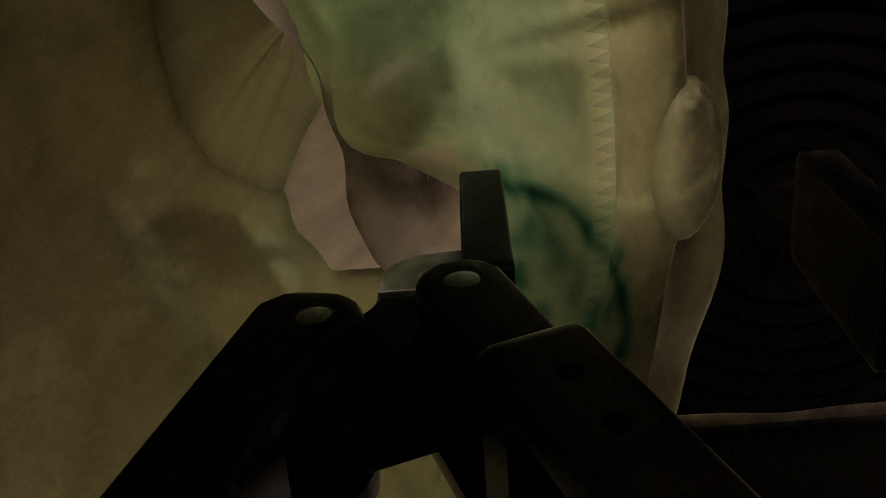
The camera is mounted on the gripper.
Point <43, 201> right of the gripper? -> Nope.
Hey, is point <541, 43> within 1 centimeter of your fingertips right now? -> Nope.
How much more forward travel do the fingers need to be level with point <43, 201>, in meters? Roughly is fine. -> 0.11
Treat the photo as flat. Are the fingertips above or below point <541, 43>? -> Below.
